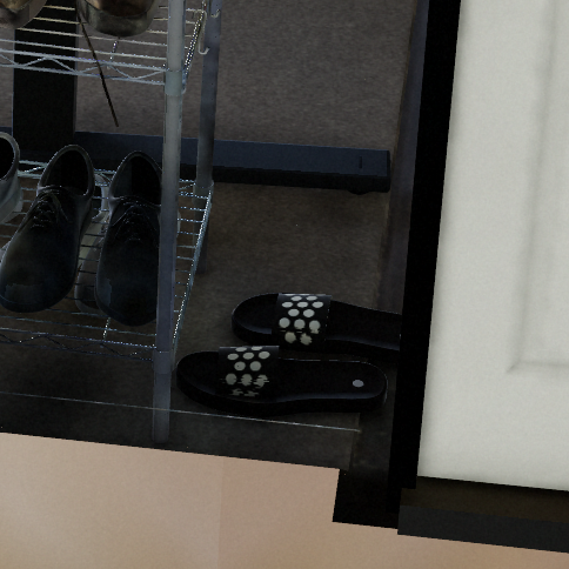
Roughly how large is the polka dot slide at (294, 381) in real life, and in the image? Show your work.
Real size ≈ 29.0 cm
Edge pixels: (175, 381), (387, 381)
Size in the image = 387 − 175 = 212 px
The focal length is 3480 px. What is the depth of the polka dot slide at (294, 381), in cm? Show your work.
Depth = focal length × real size ÷ size in the image = 3480 × 29.0 ÷ 212 = 476.0 cm
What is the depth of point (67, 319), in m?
4.858
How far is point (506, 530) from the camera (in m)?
4.490
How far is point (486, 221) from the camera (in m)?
4.302
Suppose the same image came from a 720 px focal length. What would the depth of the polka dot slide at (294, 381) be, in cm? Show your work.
Depth = focal length × real size ÷ size in the image = 720 × 29.0 ÷ 212 = 98.5 cm
